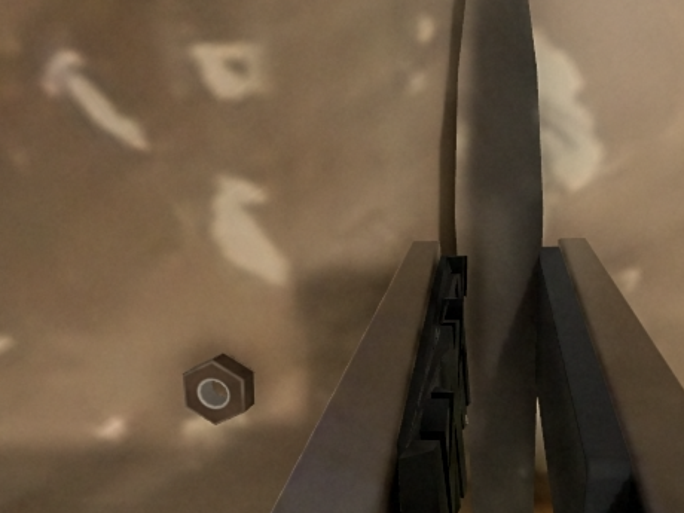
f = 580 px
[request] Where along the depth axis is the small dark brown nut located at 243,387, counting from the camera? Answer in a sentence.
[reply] The small dark brown nut located at 243,387 has a depth from the camera of 11.0 centimetres.
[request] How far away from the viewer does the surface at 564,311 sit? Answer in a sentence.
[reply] The distance between the camera and the surface at 564,311 comes out to 5.7 centimetres.
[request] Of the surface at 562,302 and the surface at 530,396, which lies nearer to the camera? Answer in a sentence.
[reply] Comparing the surface at 562,302 with the surface at 530,396, the nearer to the camera is the surface at 562,302.
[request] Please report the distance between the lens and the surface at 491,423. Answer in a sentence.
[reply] In this image, the depth of the surface at 491,423 is roughly 8.1 centimetres.
